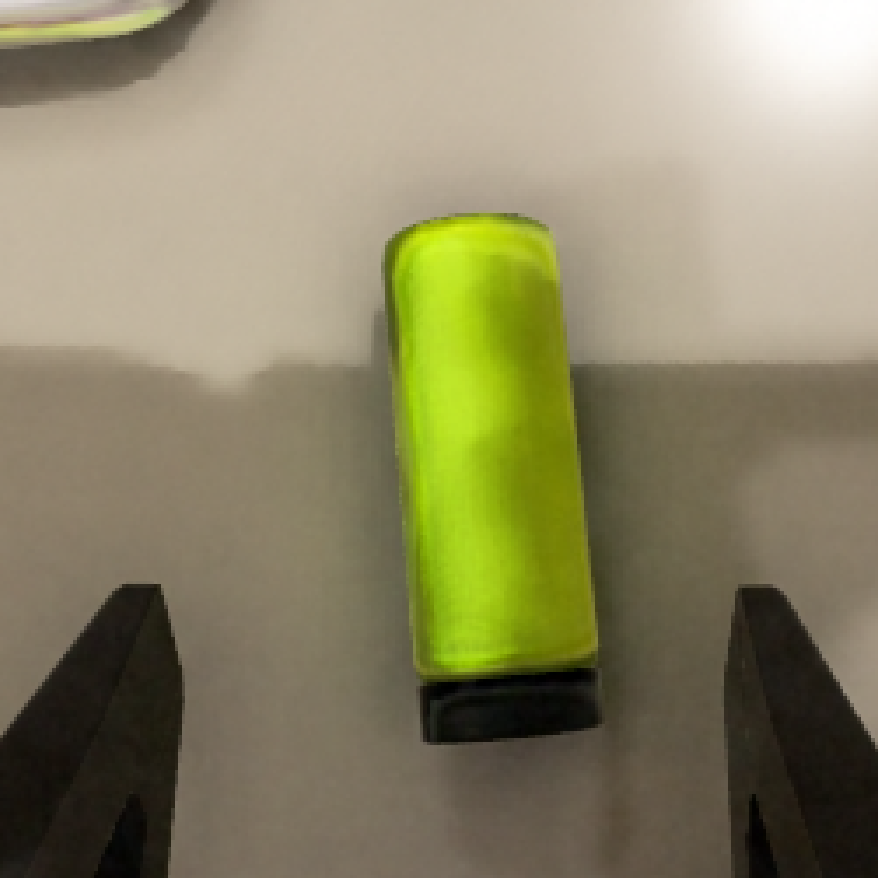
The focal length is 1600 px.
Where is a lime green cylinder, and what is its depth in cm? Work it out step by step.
Location: (473, 648)
Edge pixels: (466, 213), (514, 737)
Span in pixels = sqrt((514 - 466)^2 + (737 - 213)^2) = 526 px
True span: about 4.8 cm
Depth = focal length * true span / span in pixels = 1600 * 4.8 / 526 = 14.6 cm
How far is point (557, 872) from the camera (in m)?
0.155
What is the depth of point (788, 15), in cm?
17.2
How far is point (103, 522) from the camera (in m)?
0.162
